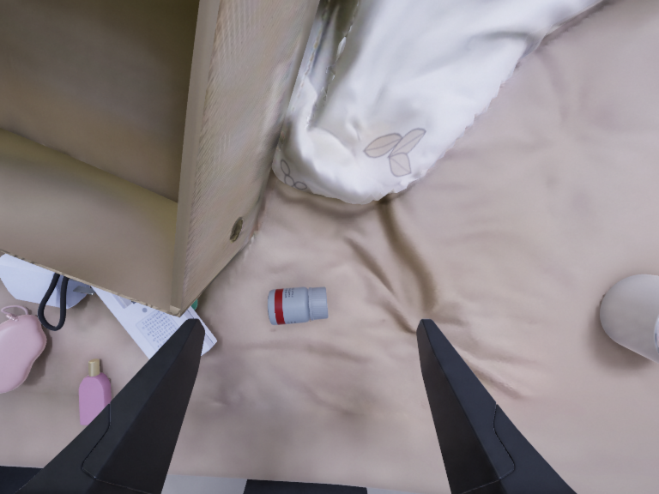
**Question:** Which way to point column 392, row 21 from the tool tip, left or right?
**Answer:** right

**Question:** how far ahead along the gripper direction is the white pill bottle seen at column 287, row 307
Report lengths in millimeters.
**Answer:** 69 millimeters

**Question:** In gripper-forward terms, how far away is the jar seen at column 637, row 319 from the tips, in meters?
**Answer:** 0.056 meters

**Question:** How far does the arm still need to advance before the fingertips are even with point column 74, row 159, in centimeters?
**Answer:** 15.7 centimeters

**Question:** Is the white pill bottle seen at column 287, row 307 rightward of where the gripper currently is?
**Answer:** no

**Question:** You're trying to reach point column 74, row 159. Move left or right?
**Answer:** left

